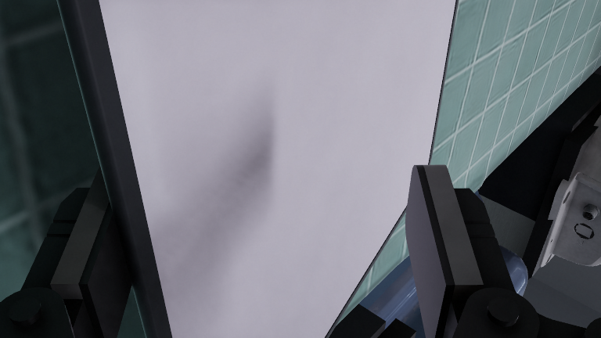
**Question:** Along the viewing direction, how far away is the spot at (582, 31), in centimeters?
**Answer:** It's 53.4 centimeters away.

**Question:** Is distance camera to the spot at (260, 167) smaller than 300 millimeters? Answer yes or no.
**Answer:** Yes.

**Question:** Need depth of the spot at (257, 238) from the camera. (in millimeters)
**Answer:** About 184 millimeters.

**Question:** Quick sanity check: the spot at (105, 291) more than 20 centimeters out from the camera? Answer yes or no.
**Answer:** No.

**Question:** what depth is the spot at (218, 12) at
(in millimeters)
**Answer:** The depth is 130 millimeters.

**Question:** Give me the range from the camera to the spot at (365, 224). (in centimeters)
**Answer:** It's 28.6 centimeters away.

